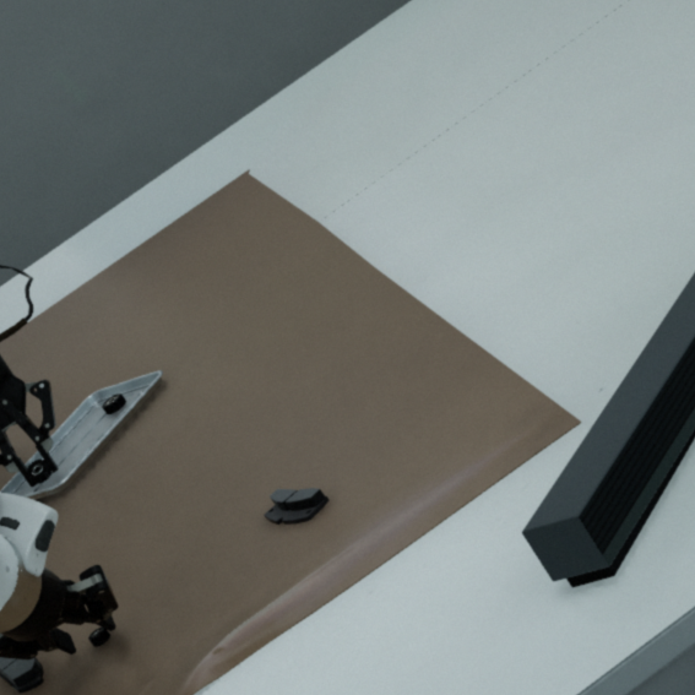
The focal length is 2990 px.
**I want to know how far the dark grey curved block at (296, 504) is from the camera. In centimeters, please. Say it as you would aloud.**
two hundred ninety-six centimetres

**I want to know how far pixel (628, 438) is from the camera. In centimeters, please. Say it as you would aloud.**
two hundred forty-nine centimetres

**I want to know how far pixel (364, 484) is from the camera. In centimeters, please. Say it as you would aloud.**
two hundred ninety-three centimetres

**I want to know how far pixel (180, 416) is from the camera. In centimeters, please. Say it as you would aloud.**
three hundred forty-seven centimetres

